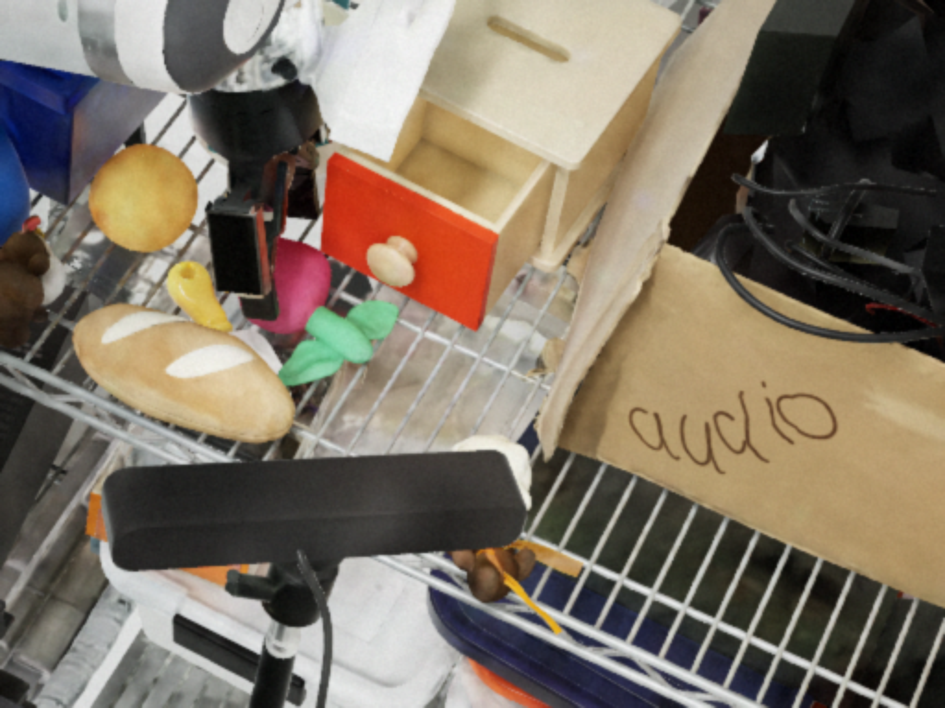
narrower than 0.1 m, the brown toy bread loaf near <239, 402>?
yes
